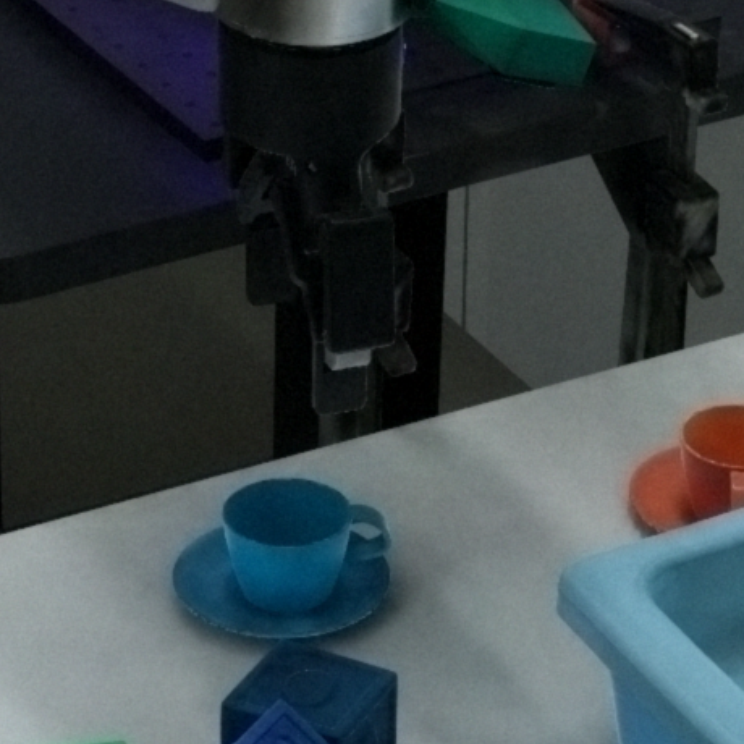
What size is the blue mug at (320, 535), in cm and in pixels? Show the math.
Real span ≈ 7.2 cm
Edge pixels: (231, 558), (386, 519)
Span in the image = √((386 - 231)² + (558 - 519)²) = 160 px
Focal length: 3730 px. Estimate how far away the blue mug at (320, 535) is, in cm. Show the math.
Distance from the camera = focal length × real span / span in the image = 3730 × 7.2 / 160 = 167.8 cm
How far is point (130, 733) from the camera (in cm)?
159.2
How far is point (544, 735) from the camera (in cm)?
160.6
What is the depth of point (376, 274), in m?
1.485
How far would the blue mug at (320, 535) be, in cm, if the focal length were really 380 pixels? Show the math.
Distance from the camera = focal length × real span / span in the image = 380 × 7.2 / 160 = 17.1 cm
